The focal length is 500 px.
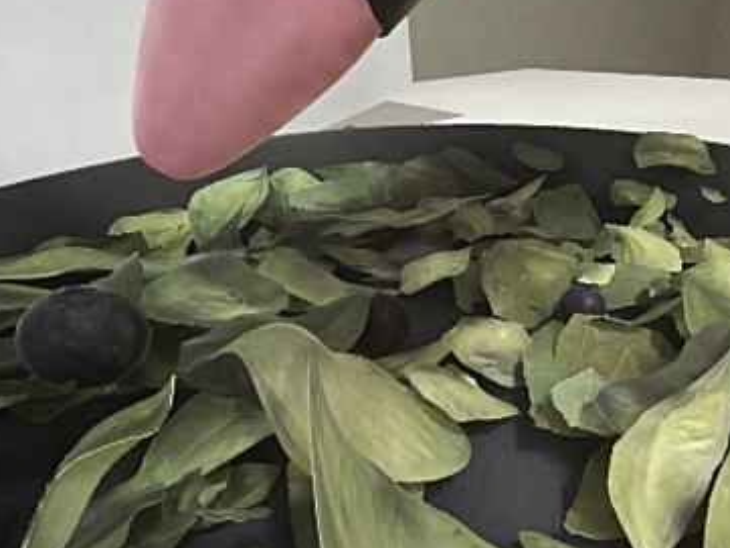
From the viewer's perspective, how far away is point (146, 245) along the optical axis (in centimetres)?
15.8

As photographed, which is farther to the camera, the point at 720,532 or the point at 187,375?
the point at 187,375

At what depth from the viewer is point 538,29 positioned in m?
1.272

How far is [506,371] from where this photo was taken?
0.096 metres

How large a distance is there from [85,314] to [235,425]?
0.027 m

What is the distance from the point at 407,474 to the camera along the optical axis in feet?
0.220

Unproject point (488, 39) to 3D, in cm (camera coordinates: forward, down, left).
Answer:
(119.3, -54.6, -30.2)

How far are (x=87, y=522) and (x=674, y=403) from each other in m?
0.073

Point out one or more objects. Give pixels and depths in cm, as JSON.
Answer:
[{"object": "blueberry", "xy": [53, 350], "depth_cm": 8.3}]

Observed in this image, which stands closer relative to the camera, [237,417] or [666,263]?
[237,417]

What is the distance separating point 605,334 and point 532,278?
0.090 ft

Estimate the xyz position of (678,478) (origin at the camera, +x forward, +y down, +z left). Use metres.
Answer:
(0.060, 0.028, -0.043)

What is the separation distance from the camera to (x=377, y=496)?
60mm

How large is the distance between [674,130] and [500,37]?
3.332 ft

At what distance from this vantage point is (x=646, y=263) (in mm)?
119

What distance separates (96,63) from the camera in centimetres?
23.1

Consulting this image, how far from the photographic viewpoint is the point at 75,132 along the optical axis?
0.736 feet

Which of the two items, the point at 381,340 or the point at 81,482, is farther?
the point at 381,340
